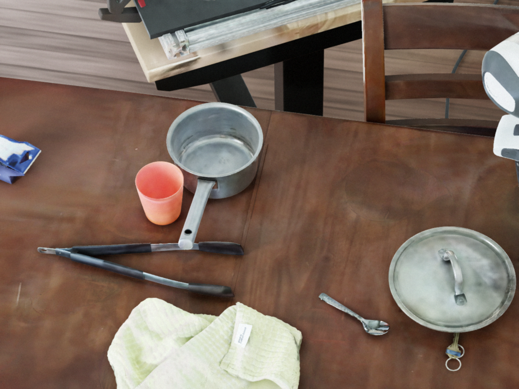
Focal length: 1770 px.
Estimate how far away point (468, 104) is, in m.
3.954
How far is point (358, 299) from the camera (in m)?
2.725
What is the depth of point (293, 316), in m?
2.710
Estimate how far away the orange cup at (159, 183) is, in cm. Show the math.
True size ≈ 10.2 cm
Edge pixels: (159, 161), (159, 224)
Apparent size = 224 − 161 = 63 px
Depth = focal length × true size / apparent size = 1770 × 10.2 / 63 = 286.6 cm
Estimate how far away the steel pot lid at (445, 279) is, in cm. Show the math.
True size ≈ 19.4 cm
Edge pixels: (388, 279), (516, 279)
Apparent size = 516 − 388 = 128 px
Depth = focal length × true size / apparent size = 1770 × 19.4 / 128 = 268.3 cm
